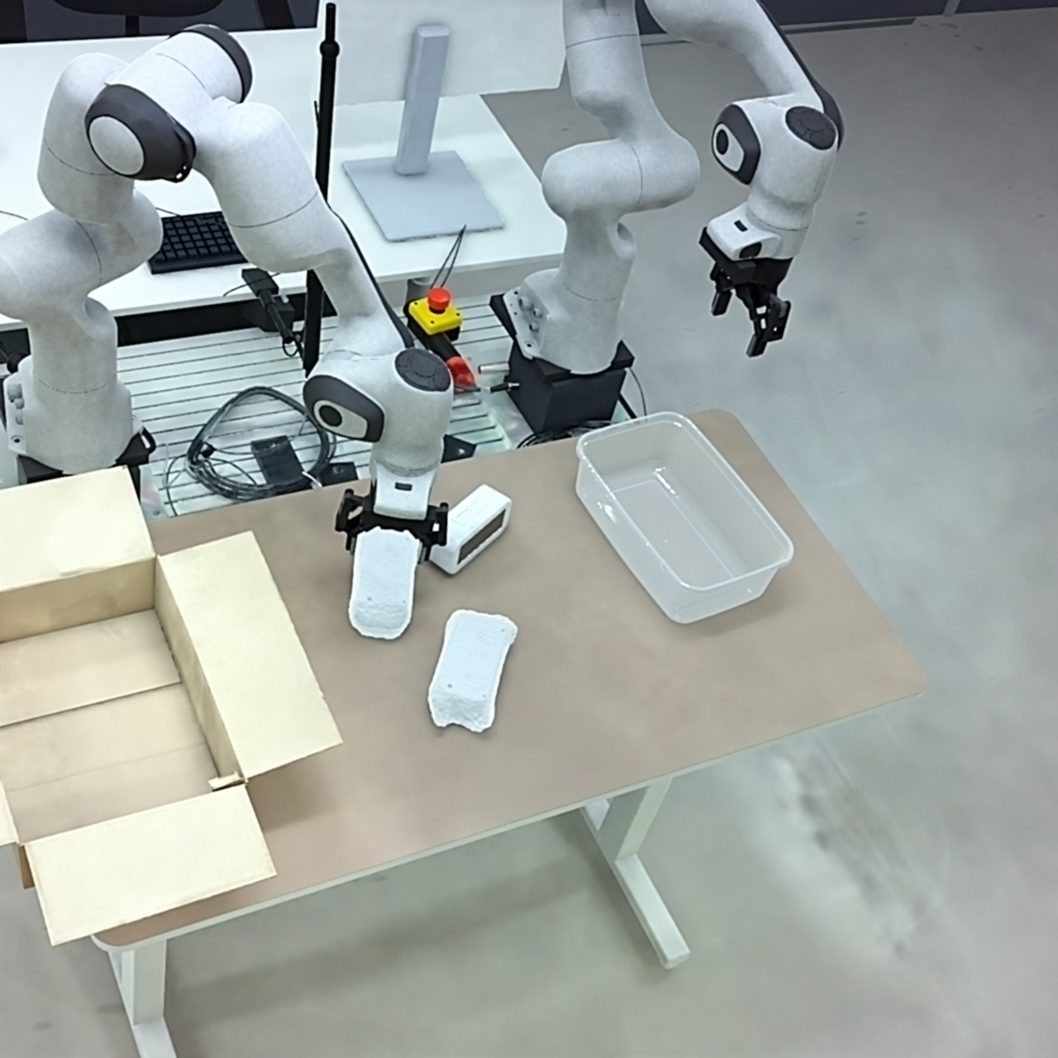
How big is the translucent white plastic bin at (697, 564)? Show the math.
Physical size ≈ 33.5 cm
Edges: (607, 426), (747, 601)
Size in pixels = √((747 - 607)² + (601 - 426)²) = 224 px
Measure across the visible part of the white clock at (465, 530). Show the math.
Physical size ≈ 14.0 cm
Edges: (432, 560), (505, 496)
Size in pixels = √((505 - 432)² + (560 - 496)²) = 97 px
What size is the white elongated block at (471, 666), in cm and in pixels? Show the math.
Physical size ≈ 15.7 cm
Edges: (456, 723), (485, 614)
Size in pixels = √((485 - 456)² + (723 - 614)²) = 113 px
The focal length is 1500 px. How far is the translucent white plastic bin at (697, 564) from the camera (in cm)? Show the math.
Distance from the camera = focal length × physical size / size in pixels = 1500 × 33.5 / 224 = 224.3 cm
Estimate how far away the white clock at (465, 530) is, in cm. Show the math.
Distance from the camera = focal length × physical size / size in pixels = 1500 × 14.0 / 97 = 216.5 cm
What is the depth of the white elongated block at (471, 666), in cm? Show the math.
Distance from the camera = focal length × physical size / size in pixels = 1500 × 15.7 / 113 = 208.4 cm
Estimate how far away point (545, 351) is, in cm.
242.7
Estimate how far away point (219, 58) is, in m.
1.639
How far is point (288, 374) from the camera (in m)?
2.543
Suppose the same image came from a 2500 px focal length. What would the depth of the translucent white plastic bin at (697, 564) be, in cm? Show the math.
Distance from the camera = focal length × physical size / size in pixels = 2500 × 33.5 / 224 = 373.9 cm
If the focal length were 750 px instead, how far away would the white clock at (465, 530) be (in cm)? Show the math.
Distance from the camera = focal length × physical size / size in pixels = 750 × 14.0 / 97 = 108.2 cm
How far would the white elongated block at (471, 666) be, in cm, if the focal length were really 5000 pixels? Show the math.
Distance from the camera = focal length × physical size / size in pixels = 5000 × 15.7 / 113 = 694.7 cm
